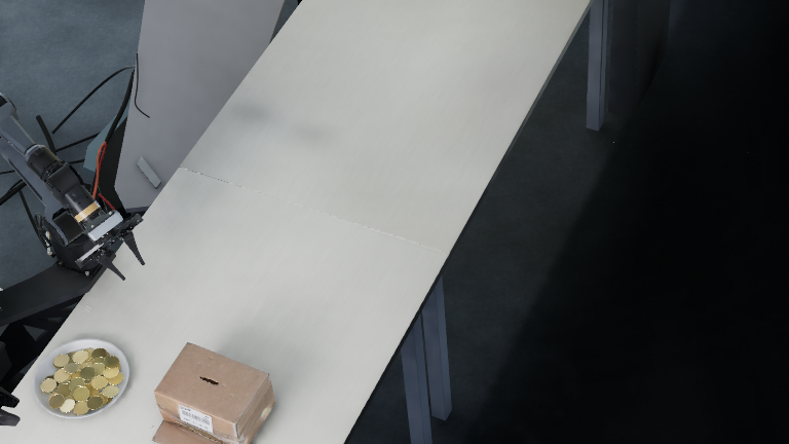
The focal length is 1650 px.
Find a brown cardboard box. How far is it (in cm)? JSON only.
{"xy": [197, 410], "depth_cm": 325.2}
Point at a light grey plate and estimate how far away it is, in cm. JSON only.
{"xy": [46, 366], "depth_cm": 346.3}
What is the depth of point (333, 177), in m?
3.764
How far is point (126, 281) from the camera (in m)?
3.609
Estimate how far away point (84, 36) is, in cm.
524.5
